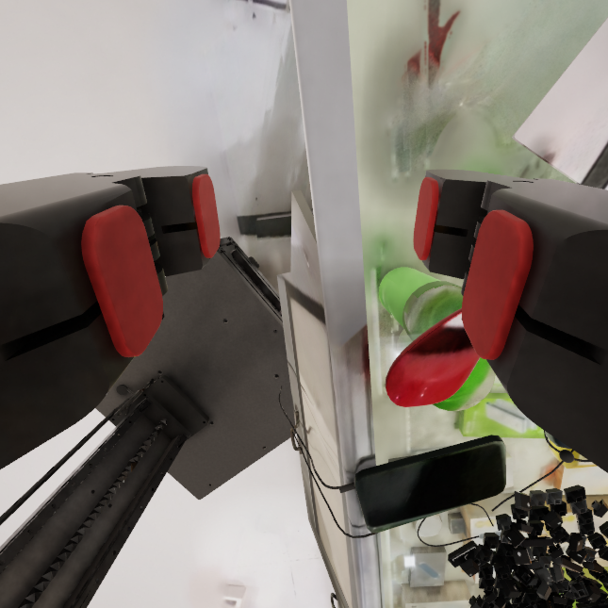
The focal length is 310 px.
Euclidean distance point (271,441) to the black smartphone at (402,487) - 22 in
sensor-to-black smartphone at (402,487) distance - 14 in
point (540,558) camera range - 15 in
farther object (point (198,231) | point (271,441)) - point (271,441)
